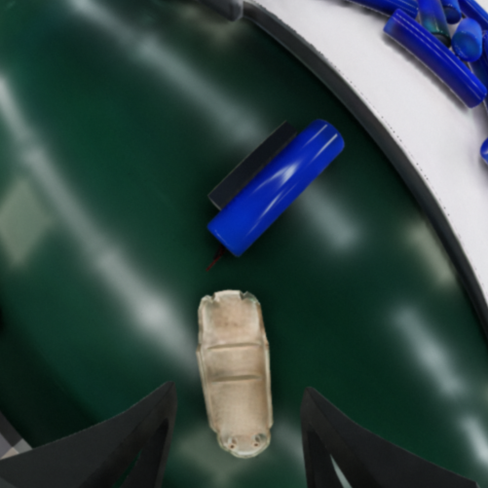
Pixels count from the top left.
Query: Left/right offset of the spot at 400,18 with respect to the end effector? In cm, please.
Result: right 8.2
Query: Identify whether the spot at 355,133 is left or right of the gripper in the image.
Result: right
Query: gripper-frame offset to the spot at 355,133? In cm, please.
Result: right 5.6, up 10.7, forward 5.1
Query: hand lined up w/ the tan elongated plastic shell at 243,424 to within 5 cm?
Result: Yes
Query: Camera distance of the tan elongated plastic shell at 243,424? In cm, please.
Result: 11.7
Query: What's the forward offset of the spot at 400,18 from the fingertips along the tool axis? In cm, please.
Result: 3.4
